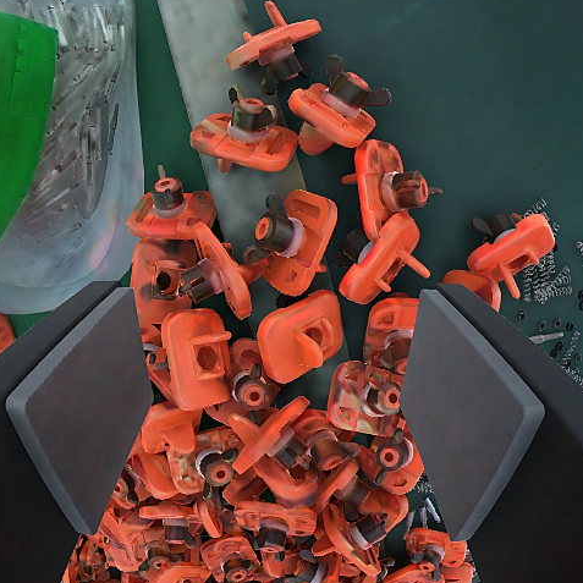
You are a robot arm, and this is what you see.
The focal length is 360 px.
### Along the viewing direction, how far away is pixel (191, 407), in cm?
11.5

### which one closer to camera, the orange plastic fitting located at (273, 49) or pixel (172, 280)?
orange plastic fitting located at (273, 49)

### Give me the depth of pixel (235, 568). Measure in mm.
142

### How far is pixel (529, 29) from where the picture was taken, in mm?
110

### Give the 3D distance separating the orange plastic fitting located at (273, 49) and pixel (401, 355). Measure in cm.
11.7

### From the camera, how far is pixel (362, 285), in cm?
11.8

